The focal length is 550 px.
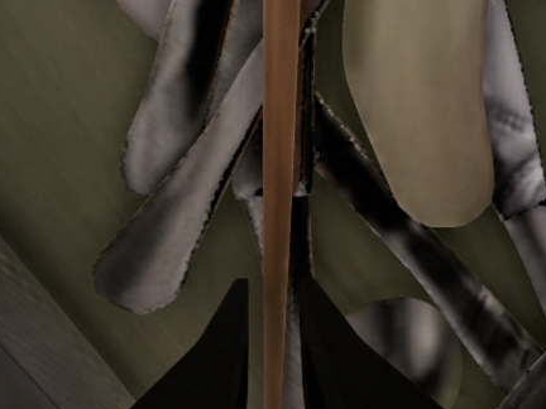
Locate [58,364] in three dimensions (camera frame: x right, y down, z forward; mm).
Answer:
(-60, 44, 154)

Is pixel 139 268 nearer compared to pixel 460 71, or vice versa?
pixel 460 71

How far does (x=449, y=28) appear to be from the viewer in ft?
0.282

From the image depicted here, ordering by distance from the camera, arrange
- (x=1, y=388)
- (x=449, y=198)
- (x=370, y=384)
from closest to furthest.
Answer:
(x=370, y=384)
(x=449, y=198)
(x=1, y=388)

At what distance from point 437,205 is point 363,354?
0.106 ft

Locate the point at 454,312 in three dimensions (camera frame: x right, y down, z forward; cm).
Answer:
(4.5, 2.7, 14.0)

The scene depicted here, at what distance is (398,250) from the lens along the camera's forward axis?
5.16 inches

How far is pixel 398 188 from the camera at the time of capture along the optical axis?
10.9cm

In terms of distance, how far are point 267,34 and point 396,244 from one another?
0.060m

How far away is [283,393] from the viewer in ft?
0.551

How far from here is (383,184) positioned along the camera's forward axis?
123 mm

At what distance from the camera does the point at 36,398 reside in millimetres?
144

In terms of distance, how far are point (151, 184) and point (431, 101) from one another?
0.223 ft

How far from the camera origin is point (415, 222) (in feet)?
0.414

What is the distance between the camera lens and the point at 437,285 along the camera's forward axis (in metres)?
0.136

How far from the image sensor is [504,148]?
11.4 centimetres

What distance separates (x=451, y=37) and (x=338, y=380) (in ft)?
0.185

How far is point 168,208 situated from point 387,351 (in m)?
0.068

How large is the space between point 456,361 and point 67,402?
106mm

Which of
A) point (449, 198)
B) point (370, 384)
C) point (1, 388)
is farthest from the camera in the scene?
point (1, 388)

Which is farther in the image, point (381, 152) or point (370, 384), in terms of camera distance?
point (381, 152)

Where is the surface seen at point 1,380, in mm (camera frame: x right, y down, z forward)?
(-67, 43, 137)

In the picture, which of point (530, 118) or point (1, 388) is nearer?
point (530, 118)
